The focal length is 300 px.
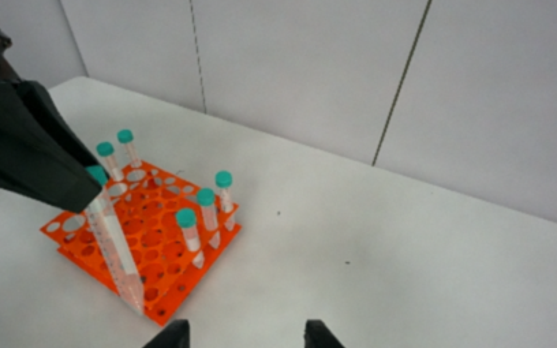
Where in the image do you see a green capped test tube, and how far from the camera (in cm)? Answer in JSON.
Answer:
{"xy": [112, 165], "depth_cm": 42.7}

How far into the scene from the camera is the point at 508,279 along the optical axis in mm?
418

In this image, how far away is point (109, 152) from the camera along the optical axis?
1.348 ft

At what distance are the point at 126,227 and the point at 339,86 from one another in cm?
41.8

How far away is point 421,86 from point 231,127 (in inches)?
14.74

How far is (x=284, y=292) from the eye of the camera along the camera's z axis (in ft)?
1.276

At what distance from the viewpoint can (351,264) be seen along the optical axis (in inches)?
16.71

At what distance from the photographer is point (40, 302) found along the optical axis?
1.194 feet

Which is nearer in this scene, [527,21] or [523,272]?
[527,21]

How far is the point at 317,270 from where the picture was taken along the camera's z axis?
1.359 feet

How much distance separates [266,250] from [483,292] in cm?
29.1

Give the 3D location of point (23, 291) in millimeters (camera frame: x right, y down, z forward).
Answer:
(-338, 156, 373)

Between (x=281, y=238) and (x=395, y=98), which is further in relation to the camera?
(x=395, y=98)

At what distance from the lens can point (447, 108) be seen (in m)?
0.472

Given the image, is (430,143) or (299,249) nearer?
(299,249)

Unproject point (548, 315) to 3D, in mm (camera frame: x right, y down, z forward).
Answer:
(332, 176, 384)

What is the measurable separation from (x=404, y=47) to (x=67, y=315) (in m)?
0.580

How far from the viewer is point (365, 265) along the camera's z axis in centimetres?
42.4
